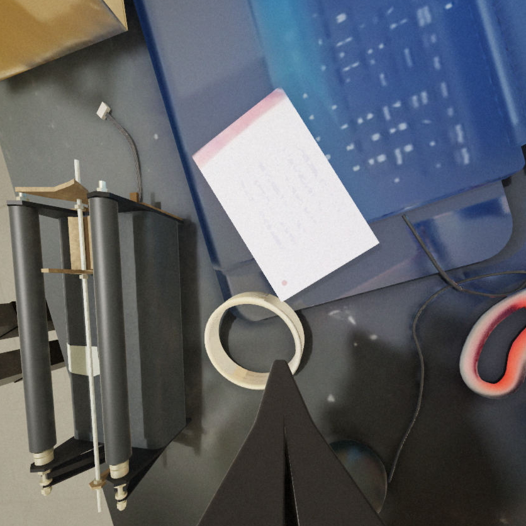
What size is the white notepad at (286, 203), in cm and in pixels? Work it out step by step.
Real size ≈ 13.8 cm
Opposite edges: (235, 121), (330, 272)
Size in the image = √((330 - 235)² + (272 - 121)²) = 178 px
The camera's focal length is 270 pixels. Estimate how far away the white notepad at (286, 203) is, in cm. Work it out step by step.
Distance = focal length · real size / size in the image = 270 · 13.8 / 178 = 20.9 cm
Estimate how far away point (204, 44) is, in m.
0.220
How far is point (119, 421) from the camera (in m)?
0.193
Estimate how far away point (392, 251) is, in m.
0.217
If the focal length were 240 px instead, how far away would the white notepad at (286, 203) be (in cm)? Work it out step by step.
Distance = focal length · real size / size in the image = 240 · 13.8 / 178 = 18.6 cm
